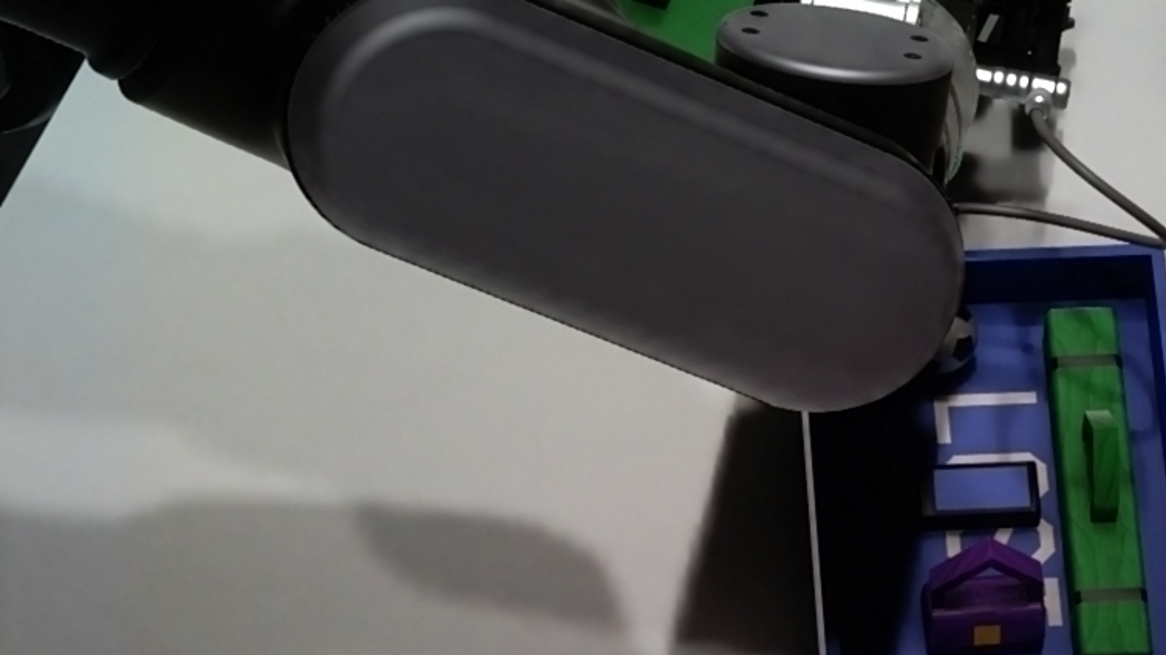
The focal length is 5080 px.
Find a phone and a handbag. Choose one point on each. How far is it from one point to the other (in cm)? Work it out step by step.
Phone: at (967, 499), depth ≈ 140.4 cm
Handbag: at (971, 615), depth ≈ 137.3 cm
Gap in the image plane ≈ 3.1 cm
Depth gap = 140.4 - 137.3 = 3.1 cm
Total distance = √(gap in the image plane² + depth gap²) = √(3.1² + 3.1²) = 4.4 cm
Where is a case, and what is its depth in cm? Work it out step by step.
Location: (1103, 553)
Opposite edges: (1058, 499), (1136, 491)
Size in the image = √((1136 - 1058)² + (499 - 491)²) = 78 px
True size ≈ 2.2 cm
Distance from the camera = focal length × true size / size in the image = 5080 × 2.2 / 78 = 143.3 cm
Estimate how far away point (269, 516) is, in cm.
141.0
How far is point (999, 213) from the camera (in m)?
1.412
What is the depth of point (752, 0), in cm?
150.3
